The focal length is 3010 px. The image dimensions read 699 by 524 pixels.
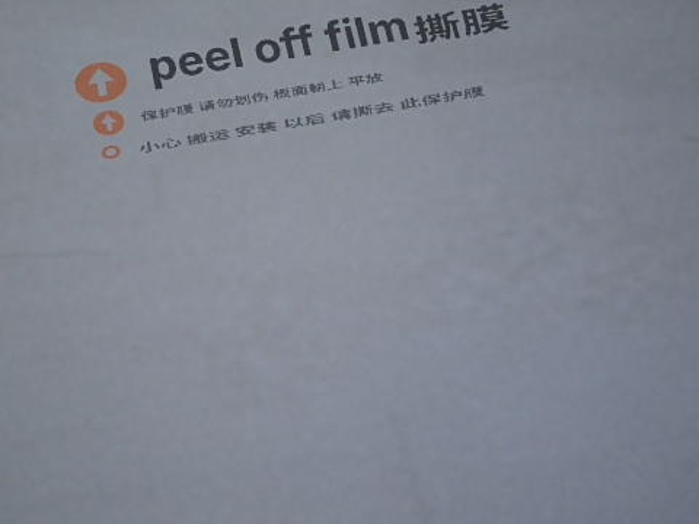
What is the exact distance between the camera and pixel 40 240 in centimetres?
93.3

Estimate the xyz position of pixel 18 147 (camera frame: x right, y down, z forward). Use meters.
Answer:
(-0.105, -0.036, 0.954)

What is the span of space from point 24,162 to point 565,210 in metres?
0.171

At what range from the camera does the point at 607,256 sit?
0.925 m

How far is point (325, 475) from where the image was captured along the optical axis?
88.3cm

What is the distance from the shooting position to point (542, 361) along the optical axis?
0.904m

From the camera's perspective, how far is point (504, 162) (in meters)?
0.947

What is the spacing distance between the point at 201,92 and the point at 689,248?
165 mm

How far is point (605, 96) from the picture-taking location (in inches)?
37.83

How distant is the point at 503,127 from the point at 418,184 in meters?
0.035

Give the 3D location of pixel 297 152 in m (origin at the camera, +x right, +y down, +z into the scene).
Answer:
(-0.016, -0.035, 0.951)

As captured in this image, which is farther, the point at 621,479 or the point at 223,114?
the point at 223,114

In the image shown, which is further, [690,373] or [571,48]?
[571,48]

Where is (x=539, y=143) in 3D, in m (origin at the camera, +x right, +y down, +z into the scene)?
(0.060, -0.037, 0.951)

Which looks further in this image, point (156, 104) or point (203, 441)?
point (156, 104)

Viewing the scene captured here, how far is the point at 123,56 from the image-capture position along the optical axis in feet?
3.196

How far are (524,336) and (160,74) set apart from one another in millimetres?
153

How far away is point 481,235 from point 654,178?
59mm

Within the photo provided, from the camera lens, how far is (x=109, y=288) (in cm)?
92.2

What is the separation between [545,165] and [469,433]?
102 mm

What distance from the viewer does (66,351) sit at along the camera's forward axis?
0.909m
